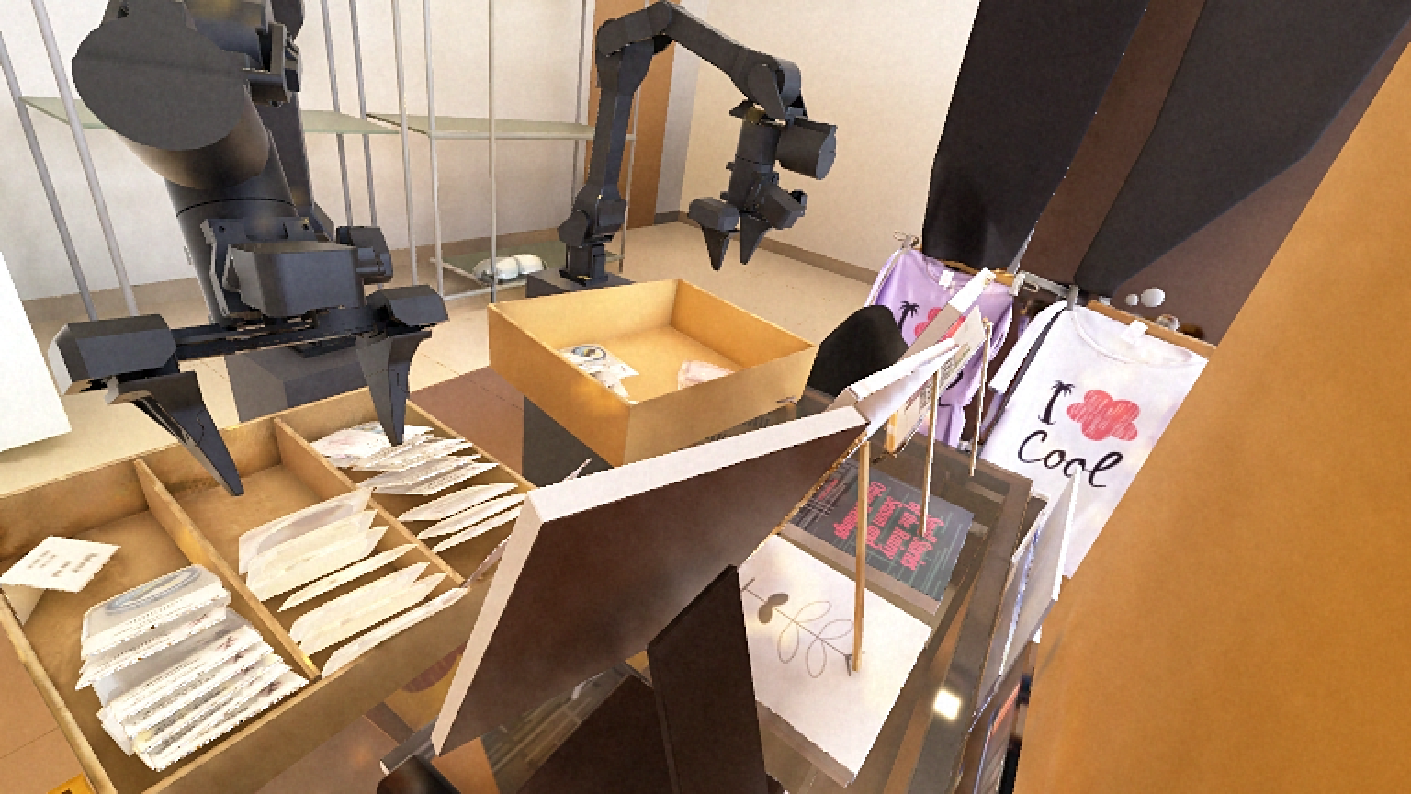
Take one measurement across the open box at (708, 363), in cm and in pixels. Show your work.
True size ≈ 36.1 cm
Edges: (518, 390), (817, 349)
Size in pixels = √((817 − 518)² + (390 − 349)²) = 302 px
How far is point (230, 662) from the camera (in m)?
0.314
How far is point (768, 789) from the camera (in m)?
0.304
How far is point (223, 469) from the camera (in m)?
0.324
